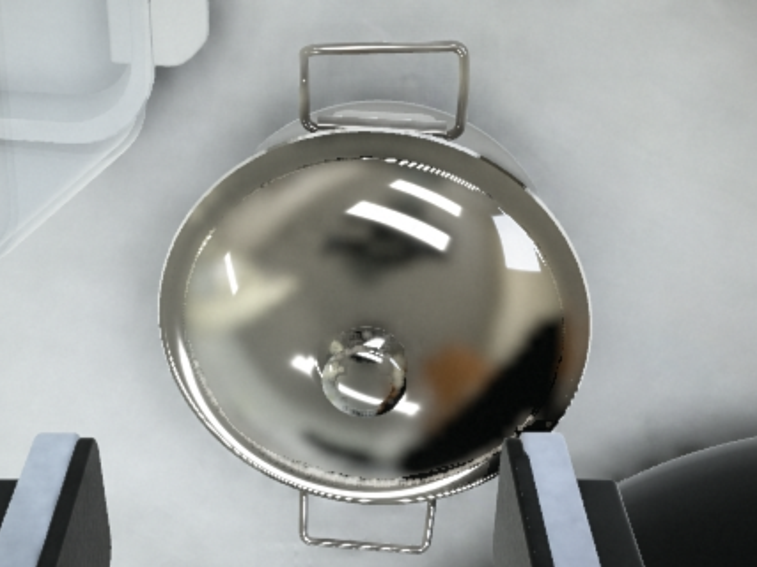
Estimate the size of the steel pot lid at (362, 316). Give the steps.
Physical span ≈ 9.6 cm
Edge pixels: (158, 316), (591, 316)
Span in the image = 591 - 158 = 433 px
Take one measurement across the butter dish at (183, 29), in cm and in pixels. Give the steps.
Physical span ≈ 1.2 cm
Edge pixels: (145, 51), (198, 51)
Span in the image = 198 - 145 = 53 px
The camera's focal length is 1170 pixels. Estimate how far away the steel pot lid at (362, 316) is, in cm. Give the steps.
Distance from the camera = focal length * physical span / span in the image = 1170 * 9.6 / 433 = 25.9 cm
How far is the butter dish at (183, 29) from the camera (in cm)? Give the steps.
Distance from the camera = focal length * physical span / span in the image = 1170 * 1.2 / 53 = 26.5 cm
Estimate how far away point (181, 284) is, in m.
0.258
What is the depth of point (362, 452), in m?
0.268
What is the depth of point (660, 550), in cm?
26.5
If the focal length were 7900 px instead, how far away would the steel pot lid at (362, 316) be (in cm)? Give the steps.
Distance from the camera = focal length * physical span / span in the image = 7900 * 9.6 / 433 = 175.2 cm
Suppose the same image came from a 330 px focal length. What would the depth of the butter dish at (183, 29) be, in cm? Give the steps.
Distance from the camera = focal length * physical span / span in the image = 330 * 1.2 / 53 = 7.5 cm
